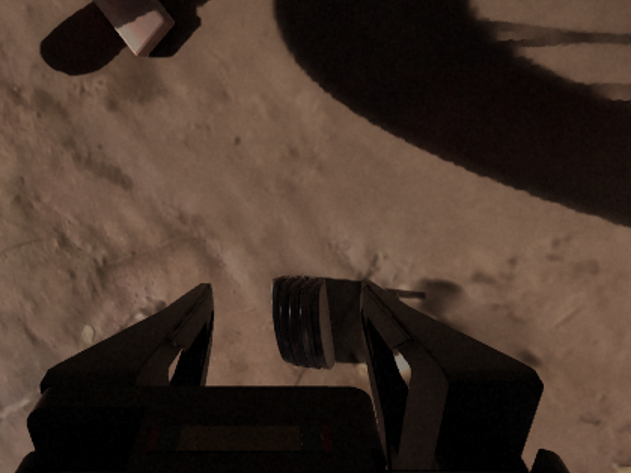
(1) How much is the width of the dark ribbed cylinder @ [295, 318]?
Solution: 0.043 m wide.
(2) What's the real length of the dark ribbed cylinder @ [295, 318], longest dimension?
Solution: Roughly 0.069 m at its longest.
